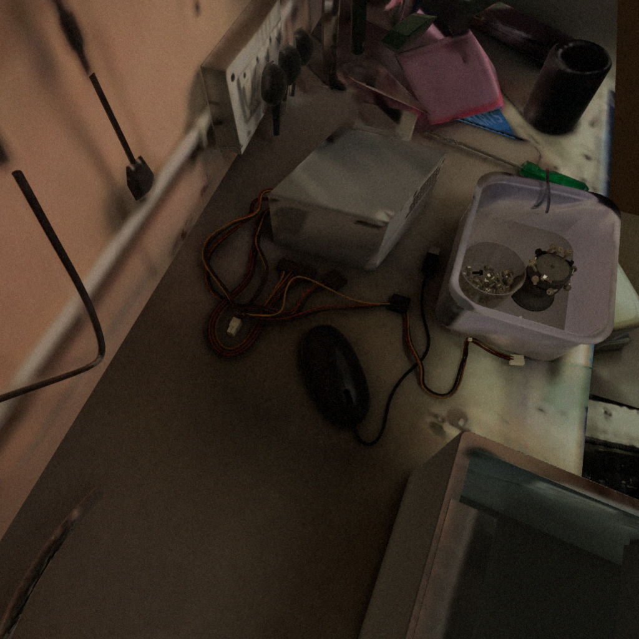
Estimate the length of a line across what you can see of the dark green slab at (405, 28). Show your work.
Actual size ~ 3.1 cm
Endpoints: (400, 21), (416, 41)
Size in the image = sqrt((416 - 400)**2 + (41 - 21)**2) = 26 px
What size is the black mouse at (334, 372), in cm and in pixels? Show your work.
Actual size ~ 10.2 cm
Endpoints: (315, 326), (355, 424)
Size in the image = sqrt((355 - 315)**2 + (424 - 326)**2) = 106 px
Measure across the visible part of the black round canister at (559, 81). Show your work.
Actual size ~ 7.7 cm
Endpoints: (540, 70), (590, 100)
Size in the image = sqrt((590 - 540)**2 + (100 - 70)**2) = 58 px
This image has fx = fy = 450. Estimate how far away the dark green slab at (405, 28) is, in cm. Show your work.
Distance from the camera = focal length * actual size / size in the image = 450 * 3.1 / 26 = 53.7 cm
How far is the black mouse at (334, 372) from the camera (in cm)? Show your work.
Distance from the camera = focal length * actual size / size in the image = 450 * 10.2 / 106 = 43.3 cm
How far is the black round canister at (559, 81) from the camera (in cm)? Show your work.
Distance from the camera = focal length * actual size / size in the image = 450 * 7.7 / 58 = 59.7 cm
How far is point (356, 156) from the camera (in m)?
0.476
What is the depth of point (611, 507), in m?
0.263
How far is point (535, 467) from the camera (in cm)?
25.5
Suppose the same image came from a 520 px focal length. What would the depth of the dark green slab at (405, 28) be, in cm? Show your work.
Distance from the camera = focal length * actual size / size in the image = 520 * 3.1 / 26 = 62.0 cm
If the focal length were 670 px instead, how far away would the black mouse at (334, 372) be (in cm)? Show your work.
Distance from the camera = focal length * actual size / size in the image = 670 * 10.2 / 106 = 64.5 cm
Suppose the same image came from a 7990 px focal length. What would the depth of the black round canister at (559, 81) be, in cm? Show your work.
Distance from the camera = focal length * actual size / size in the image = 7990 * 7.7 / 58 = 1060.7 cm
